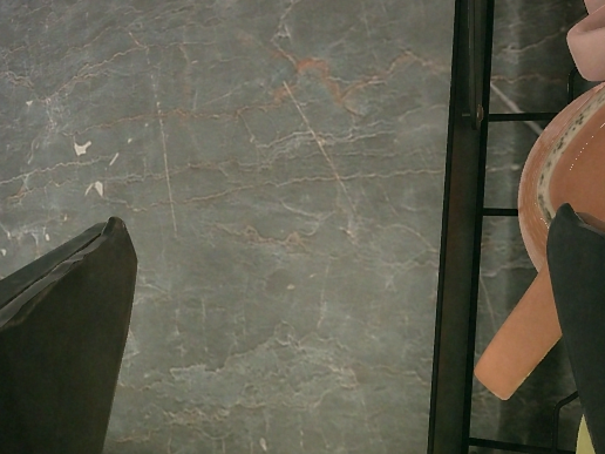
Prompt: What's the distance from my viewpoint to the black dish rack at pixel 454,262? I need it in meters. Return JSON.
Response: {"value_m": 0.274}

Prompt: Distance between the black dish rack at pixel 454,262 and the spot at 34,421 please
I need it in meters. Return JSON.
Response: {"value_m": 0.192}

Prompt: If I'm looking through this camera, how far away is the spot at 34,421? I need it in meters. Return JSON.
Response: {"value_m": 0.105}

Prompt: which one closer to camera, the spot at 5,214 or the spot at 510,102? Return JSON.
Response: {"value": "spot at 510,102"}

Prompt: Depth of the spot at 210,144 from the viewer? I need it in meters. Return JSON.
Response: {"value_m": 0.388}

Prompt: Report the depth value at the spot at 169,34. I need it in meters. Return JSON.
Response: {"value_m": 0.402}

